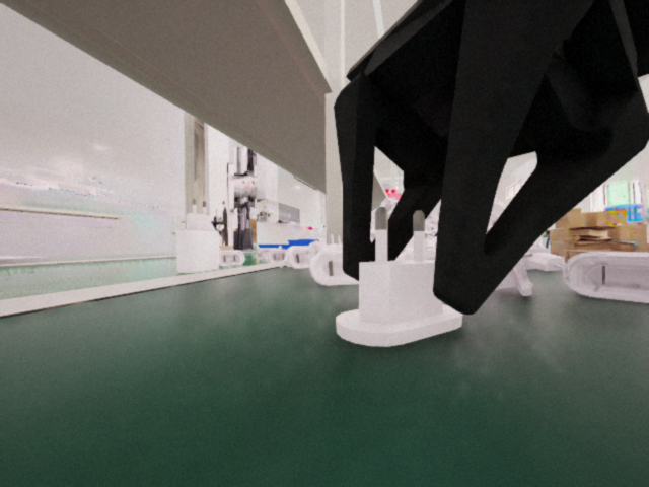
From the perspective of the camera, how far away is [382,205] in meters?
0.560

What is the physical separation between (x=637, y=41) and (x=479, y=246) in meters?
0.085

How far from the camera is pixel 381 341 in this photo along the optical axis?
68 millimetres

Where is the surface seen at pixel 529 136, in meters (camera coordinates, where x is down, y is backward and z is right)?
(-0.033, -0.079, 0.063)

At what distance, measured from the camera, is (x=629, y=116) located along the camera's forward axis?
0.068m

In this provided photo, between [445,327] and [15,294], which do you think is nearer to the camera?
[445,327]

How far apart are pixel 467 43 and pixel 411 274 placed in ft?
0.199

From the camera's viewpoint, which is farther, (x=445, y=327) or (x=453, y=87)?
(x=453, y=87)

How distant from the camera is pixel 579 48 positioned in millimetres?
63

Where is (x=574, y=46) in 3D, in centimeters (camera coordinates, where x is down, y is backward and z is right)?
(-4.9, -6.3, 6.2)

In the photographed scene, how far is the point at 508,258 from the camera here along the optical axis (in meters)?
0.068

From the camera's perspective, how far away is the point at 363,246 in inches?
3.74

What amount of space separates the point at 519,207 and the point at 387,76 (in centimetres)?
6.6

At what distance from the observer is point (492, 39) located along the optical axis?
0.057 m

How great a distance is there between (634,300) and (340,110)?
0.534ft

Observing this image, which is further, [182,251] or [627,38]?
[182,251]

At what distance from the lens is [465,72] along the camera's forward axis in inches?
2.42

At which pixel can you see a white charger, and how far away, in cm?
(199, 254), 28.4 cm
